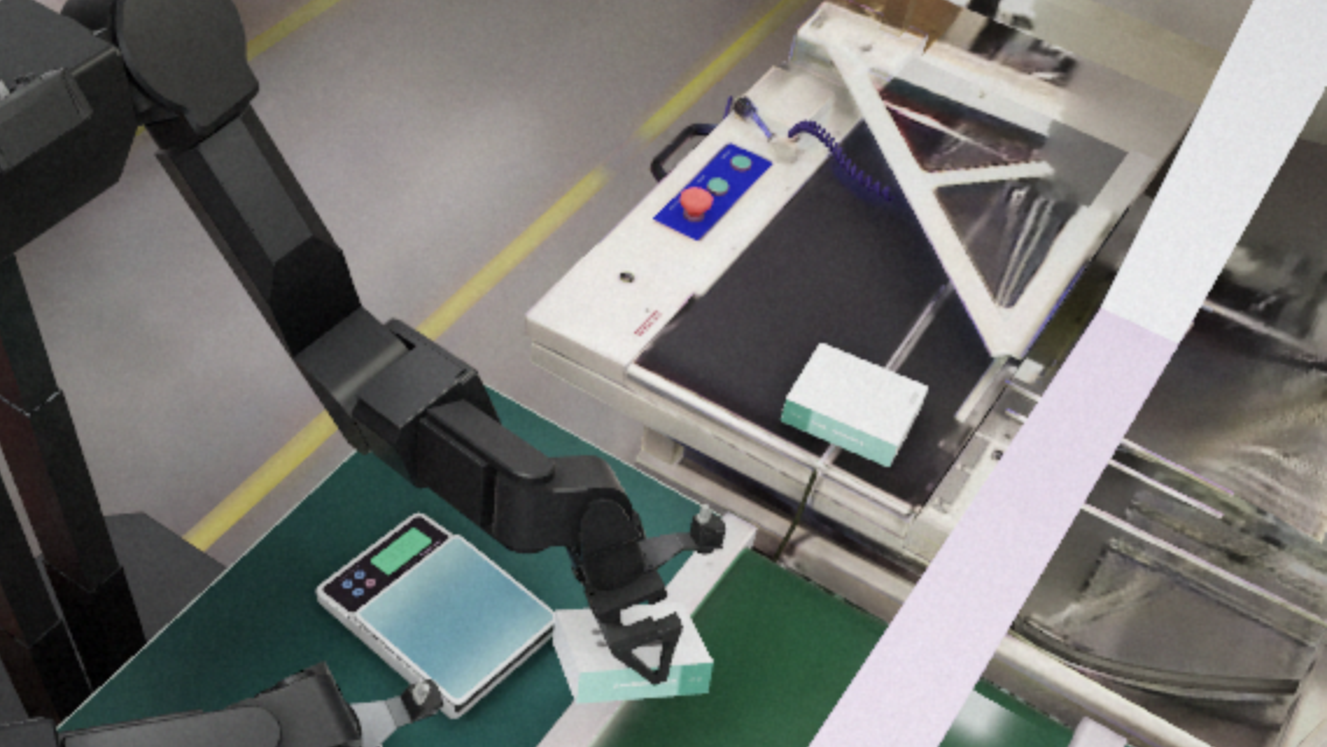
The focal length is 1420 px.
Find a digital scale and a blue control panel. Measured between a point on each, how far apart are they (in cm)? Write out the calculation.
Digital scale: pixel (453, 638), depth ~ 138.9 cm
Blue control panel: pixel (719, 166), depth ~ 179.2 cm
Gap in the image plane ~ 64.0 cm
Depth gap = 179.2 - 138.9 = 40.3 cm
Distance = sqrt(gap in the image plane**2 + depth gap**2) = sqrt(64.0**2 + 40.3**2) = 75.6 cm
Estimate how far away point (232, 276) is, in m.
2.810
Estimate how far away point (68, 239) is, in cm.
284.1
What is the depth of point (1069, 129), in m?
1.841
